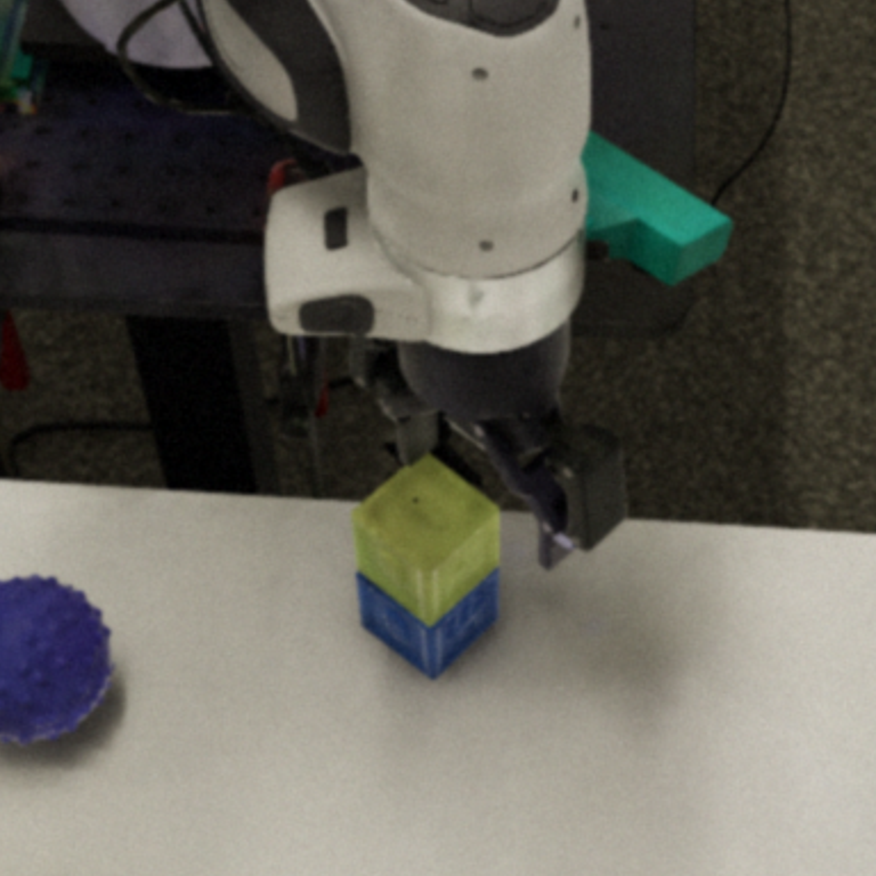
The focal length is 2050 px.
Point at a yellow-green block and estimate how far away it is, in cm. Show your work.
Position in the image: (395, 532)
Edges: (378, 488), (476, 586)
Span in pixels = √((476 − 378)² + (586 − 488)²) = 139 px
True span ≈ 7.5 cm
Distance from the camera = focal length × true span / span in pixels = 2050 × 7.5 / 139 = 110.6 cm
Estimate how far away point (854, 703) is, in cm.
110.6
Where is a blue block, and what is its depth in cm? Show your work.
Position in the image: (473, 614)
Edges: (362, 626), (494, 621)
Span in pixels = √((494 − 362)² + (626 − 621)²) = 132 px
True span ≈ 7.1 cm
Distance from the camera = focal length × true span / span in pixels = 2050 × 7.1 / 132 = 110.3 cm
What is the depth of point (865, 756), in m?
1.089
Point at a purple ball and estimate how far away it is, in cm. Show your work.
Position in the image: (28, 674)
Edges: (15, 577), (35, 738)
Span in pixels = √((35 − 15)² + (738 − 577)²) = 162 px
True span ≈ 8.1 cm
Distance from the camera = focal length × true span / span in pixels = 2050 × 8.1 / 162 = 102.5 cm
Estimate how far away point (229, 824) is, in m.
1.046
